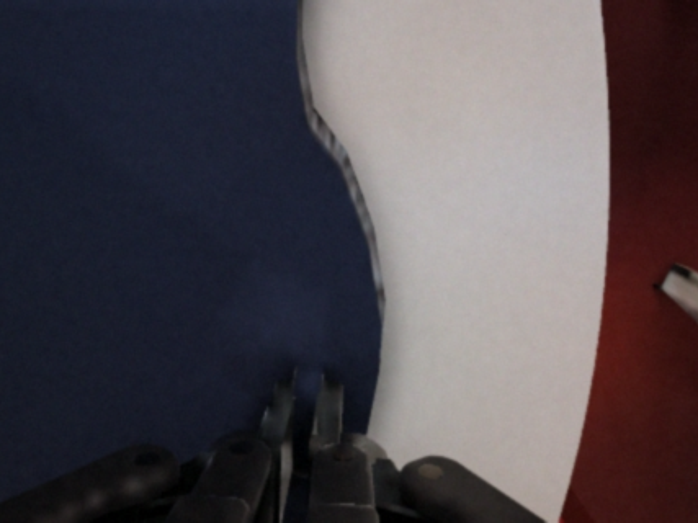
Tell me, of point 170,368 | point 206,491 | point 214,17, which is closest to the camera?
point 206,491

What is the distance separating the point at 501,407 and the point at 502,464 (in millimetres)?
19

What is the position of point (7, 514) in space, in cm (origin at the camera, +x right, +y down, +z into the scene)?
(-5.8, 4.3, 9.4)

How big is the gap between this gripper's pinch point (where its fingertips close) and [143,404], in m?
0.05

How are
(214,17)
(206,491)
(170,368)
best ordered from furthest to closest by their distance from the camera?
1. (170,368)
2. (214,17)
3. (206,491)

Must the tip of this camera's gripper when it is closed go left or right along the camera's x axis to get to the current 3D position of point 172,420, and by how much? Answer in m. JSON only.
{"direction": "left", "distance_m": 0.041}

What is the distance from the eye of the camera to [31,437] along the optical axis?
168 mm

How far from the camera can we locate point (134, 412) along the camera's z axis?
0.17 meters

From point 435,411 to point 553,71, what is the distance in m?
0.10

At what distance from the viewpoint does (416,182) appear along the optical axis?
0.511 feet

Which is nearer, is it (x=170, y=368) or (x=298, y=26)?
(x=298, y=26)

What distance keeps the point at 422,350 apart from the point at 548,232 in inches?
1.98

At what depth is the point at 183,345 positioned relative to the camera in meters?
0.16

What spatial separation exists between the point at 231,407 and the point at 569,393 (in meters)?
0.10

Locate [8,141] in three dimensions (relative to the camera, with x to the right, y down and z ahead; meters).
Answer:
(-0.092, -0.033, 0.149)

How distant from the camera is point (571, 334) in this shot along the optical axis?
16.4cm

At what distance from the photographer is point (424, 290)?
16.2 cm

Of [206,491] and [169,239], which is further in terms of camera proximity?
[169,239]

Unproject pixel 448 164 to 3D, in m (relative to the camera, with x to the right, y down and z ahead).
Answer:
(0.028, -0.027, 0.155)

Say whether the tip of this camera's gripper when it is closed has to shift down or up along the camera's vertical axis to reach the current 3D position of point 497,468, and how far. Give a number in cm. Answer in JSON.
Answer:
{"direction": "down", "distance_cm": 2.0}

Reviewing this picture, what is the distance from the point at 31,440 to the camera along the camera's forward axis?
0.17 meters

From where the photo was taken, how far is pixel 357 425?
0.16 meters

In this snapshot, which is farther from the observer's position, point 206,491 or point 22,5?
point 22,5

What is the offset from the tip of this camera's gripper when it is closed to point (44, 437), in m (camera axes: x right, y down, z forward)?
(-0.081, 0.009, 0.004)

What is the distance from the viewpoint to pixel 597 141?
153 millimetres

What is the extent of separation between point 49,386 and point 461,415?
0.410ft
